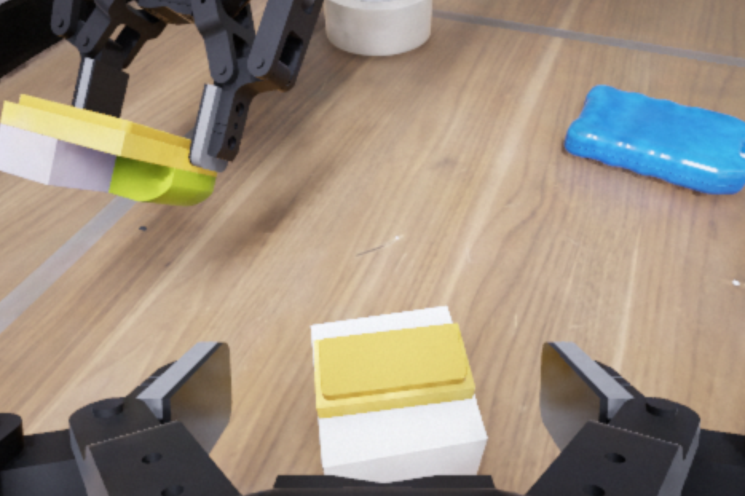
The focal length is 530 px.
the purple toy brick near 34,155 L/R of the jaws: Left
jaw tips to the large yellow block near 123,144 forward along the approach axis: 7.2 cm
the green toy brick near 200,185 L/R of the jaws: Left
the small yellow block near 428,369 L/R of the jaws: Right
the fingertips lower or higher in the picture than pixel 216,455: Higher
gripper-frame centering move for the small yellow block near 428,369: 1.7 cm right; 2.5 cm down
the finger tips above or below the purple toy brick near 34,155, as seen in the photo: Below
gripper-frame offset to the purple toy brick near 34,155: 14.5 cm left; 6.0 cm up; 8.4 cm forward
